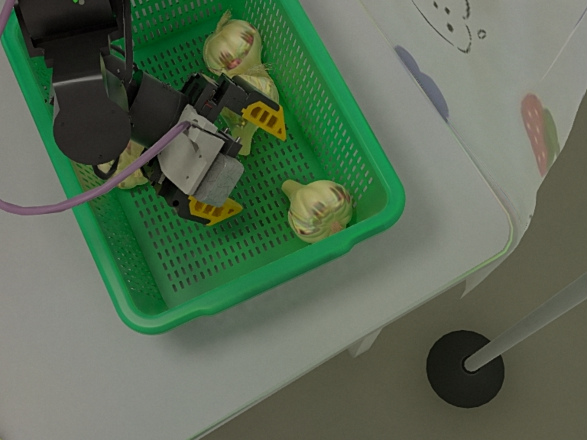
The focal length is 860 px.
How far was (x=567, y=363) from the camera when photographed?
157.0 cm

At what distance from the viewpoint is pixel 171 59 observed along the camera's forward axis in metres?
0.905

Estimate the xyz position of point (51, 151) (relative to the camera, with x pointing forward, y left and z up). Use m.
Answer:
(0.755, 0.216, 0.061)

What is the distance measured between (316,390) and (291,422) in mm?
73

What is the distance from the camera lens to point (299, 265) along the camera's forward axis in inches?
28.72

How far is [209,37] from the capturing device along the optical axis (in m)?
0.877

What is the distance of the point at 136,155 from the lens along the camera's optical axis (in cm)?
80.9

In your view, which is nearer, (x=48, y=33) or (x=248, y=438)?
(x=48, y=33)

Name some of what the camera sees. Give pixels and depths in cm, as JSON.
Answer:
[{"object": "green plastic basket", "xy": [250, 278], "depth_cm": 72.5}, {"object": "pale yellow garlic bulb", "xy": [318, 202], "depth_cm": 79.3}]

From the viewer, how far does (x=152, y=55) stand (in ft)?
2.969

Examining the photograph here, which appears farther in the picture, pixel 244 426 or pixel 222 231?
pixel 244 426

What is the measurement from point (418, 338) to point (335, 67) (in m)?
0.883

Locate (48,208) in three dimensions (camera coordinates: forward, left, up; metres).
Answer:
(0.612, 0.177, 0.009)

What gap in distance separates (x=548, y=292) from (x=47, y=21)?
1.204m

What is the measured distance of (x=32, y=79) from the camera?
2.552ft

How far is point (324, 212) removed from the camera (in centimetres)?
79.3

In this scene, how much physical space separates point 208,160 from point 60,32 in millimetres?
153

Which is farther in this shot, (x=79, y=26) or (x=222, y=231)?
(x=222, y=231)
